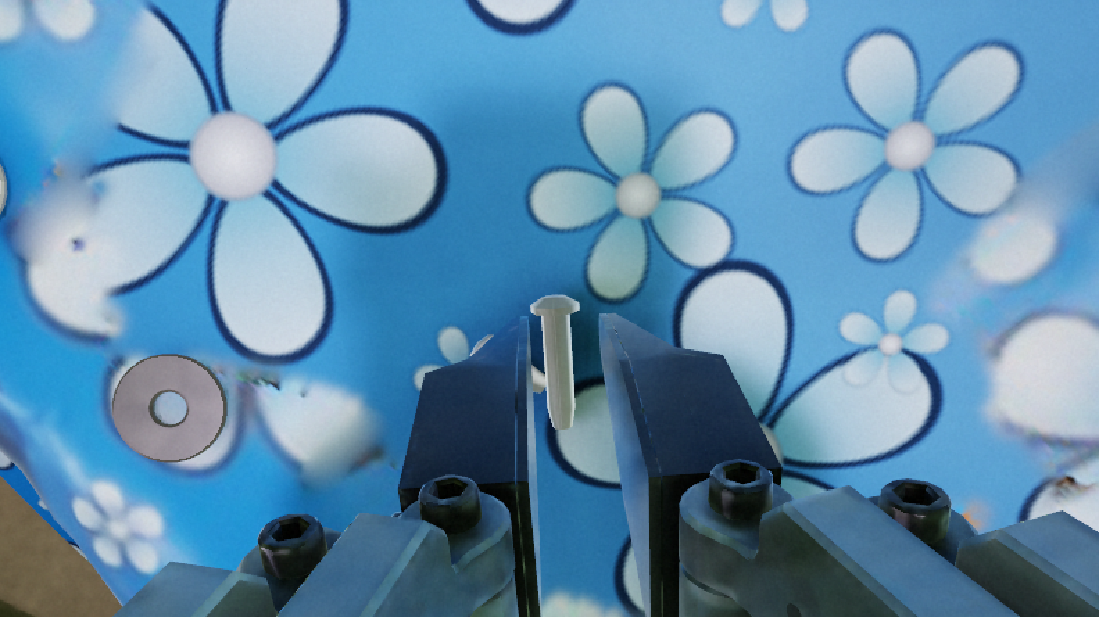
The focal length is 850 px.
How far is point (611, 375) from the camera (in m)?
0.117
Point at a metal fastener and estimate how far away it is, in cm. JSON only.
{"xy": [561, 377], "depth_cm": 14.6}
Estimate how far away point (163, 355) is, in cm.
14.4
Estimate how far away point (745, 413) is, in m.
0.088
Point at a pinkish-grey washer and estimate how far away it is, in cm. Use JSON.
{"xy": [192, 386], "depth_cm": 14.5}
